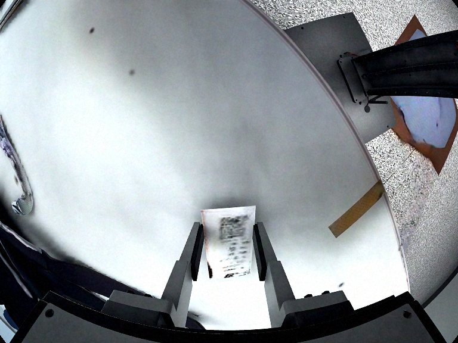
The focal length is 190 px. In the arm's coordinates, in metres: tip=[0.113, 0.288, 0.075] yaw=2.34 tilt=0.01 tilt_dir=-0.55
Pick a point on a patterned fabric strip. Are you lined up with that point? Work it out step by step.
Patterned fabric strip: at (24, 199)
Going straight down, the gripper lands at: (228, 218)
Error right in the image ≈ -0.267 m
Error up in the image ≈ 0.003 m
Image right, in the arm's axes = (cos(yaw), sin(yaw)) = (cos(2.34), sin(2.34)) = (-0.696, 0.718)
Image up, in the arm's axes = (-sin(yaw), cos(yaw)) = (-0.718, -0.696)
Move = error right × image right + error up × image up = -0.267 × (-0.696, 0.718) + 0.003 × (-0.718, -0.696) = (0.184, -0.194) m
Goal = tip + move = (0.113, 0.288) + (0.184, -0.194) = (0.297, 0.094) m
Length of the move = √(0.184² + (-0.194)²) = 0.267 m
Lined up (within 0.02 m)? 0.267 ≥ 0.02, so no
